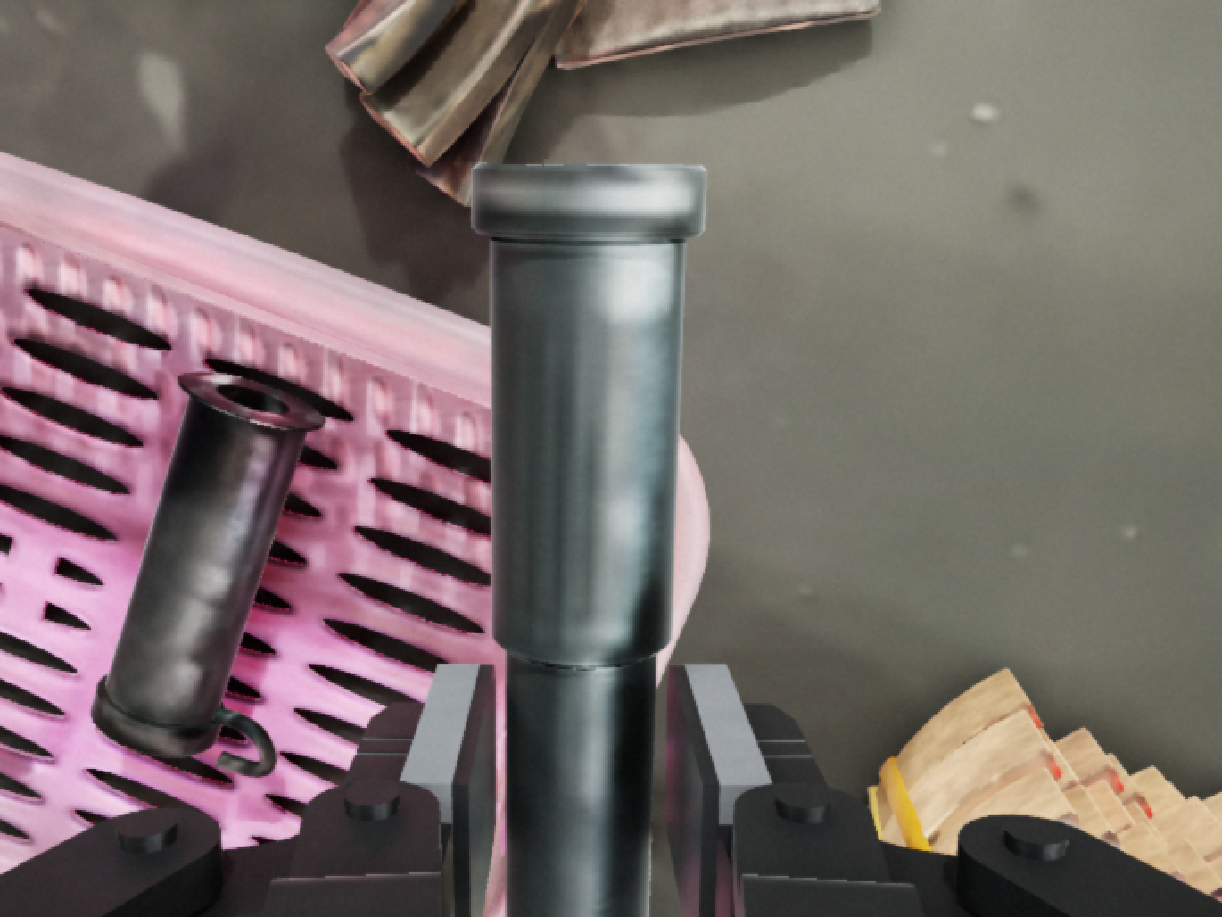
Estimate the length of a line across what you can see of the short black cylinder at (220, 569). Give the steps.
True span ≈ 8.4 cm
Edges: (178, 756), (262, 383)
Span in pixels = √((262 - 178)² + (756 - 383)²) = 382 px
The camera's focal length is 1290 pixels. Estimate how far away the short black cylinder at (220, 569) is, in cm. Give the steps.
Depth = focal length × true span / span in pixels = 1290 × 8.4 / 382 = 28.4 cm
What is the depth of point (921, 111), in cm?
26.3
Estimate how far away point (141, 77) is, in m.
0.283
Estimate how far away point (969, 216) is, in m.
0.266
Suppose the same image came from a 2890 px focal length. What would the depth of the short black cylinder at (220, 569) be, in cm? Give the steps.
Depth = focal length × true span / span in pixels = 2890 × 8.4 / 382 = 63.5 cm
